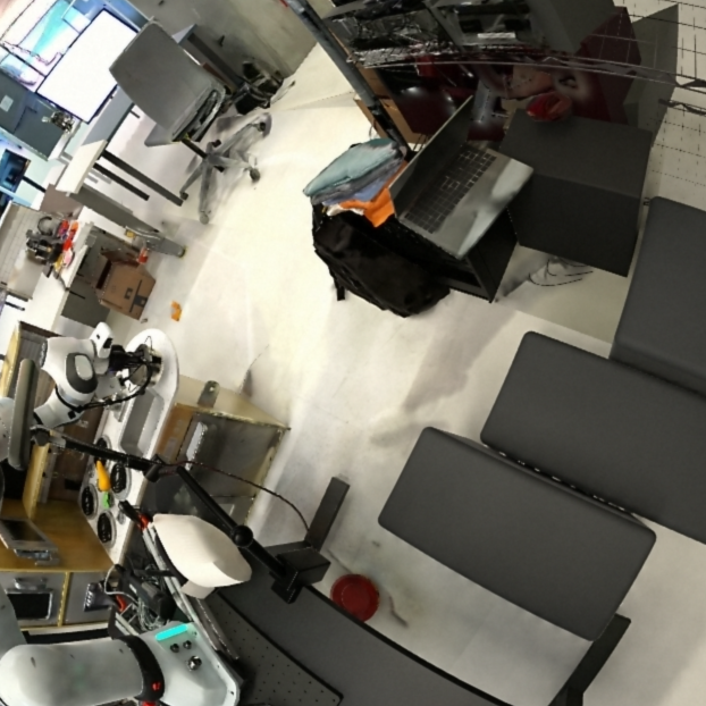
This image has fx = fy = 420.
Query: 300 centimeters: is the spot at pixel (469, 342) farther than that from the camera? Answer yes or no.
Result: No.
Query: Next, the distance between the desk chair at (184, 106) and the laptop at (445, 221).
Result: 190.0 centimeters.
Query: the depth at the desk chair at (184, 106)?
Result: 195.1 centimeters.
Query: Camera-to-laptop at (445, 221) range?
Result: 95.4 centimeters.
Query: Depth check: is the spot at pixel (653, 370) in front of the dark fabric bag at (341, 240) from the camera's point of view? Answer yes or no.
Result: Yes.
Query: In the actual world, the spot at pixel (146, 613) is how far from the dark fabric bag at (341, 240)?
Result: 110.9 centimeters.
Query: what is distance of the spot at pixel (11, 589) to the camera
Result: 76.9 centimeters.
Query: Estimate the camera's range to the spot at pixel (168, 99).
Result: 187.9 centimeters.
